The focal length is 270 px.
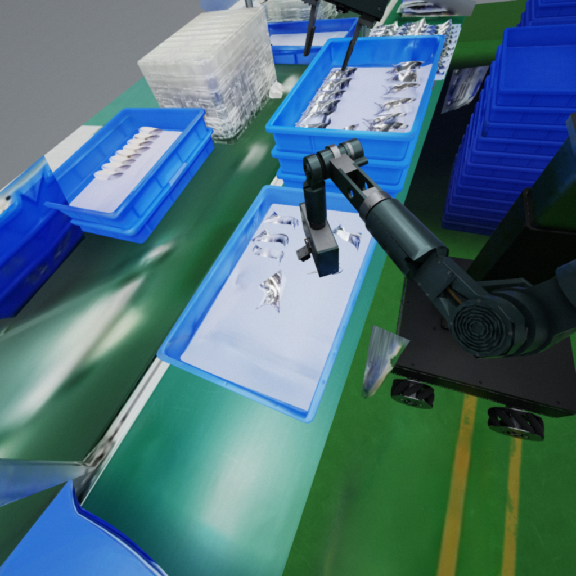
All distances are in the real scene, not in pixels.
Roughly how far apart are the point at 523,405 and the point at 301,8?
85.42 inches

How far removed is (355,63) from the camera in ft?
3.218

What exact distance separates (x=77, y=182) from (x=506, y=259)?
1420mm

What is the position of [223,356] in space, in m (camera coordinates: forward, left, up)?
(0.631, 0.150, -0.160)

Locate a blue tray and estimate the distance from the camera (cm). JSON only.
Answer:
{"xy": [230, 261], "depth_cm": 74.5}

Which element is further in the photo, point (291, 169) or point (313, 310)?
point (291, 169)

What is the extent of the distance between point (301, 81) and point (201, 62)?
34.7 centimetres

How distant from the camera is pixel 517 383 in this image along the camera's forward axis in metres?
0.917

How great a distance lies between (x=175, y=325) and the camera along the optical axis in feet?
2.039

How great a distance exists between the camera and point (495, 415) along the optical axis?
101.4 centimetres

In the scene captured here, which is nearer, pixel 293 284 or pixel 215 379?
pixel 215 379

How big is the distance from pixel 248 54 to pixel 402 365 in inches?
52.42

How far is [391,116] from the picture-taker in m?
0.749

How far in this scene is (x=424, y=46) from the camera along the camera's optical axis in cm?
87.6

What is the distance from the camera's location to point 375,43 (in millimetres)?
917

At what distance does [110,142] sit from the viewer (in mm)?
1100

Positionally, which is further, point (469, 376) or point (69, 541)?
point (469, 376)

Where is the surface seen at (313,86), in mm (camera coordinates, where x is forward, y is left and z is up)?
(907, -86, 675)
